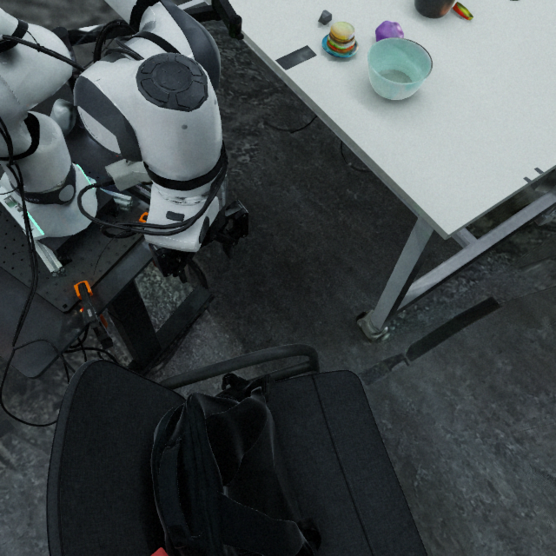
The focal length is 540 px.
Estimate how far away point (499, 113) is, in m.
1.35
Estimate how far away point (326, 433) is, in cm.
128.9
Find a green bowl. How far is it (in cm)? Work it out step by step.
Location: (407, 64)
Opposite edges: (368, 68), (432, 68)
Span in the image = 432 − 368 = 64 px
Physical span ≈ 15.5 cm
Distance from the camera = focal length × physical span ÷ span in the image = 540 × 15.5 ÷ 64 = 130.8 cm
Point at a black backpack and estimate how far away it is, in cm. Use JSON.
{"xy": [234, 465], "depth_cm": 92.9}
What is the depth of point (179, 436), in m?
0.90
